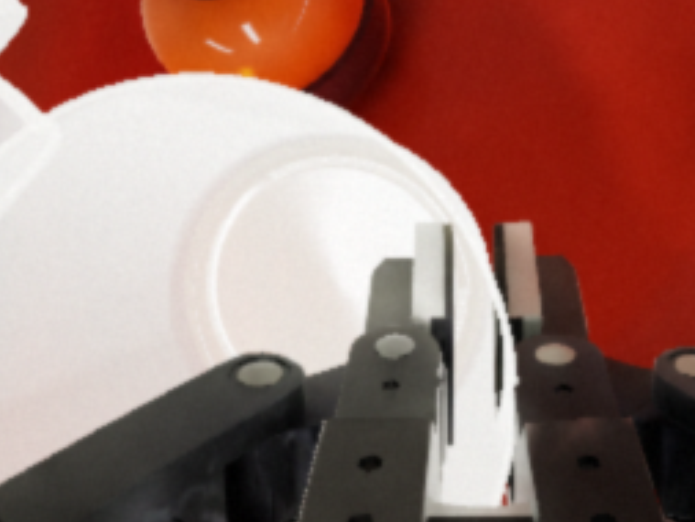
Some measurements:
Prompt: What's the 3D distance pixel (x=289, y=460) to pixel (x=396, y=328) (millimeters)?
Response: 23 millimeters.

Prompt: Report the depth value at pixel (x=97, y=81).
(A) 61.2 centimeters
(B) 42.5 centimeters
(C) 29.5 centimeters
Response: C

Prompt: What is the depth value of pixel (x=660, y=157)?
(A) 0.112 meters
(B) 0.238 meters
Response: B

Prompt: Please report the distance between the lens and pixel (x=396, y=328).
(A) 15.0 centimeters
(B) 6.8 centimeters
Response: A

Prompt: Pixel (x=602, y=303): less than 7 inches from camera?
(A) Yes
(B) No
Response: B

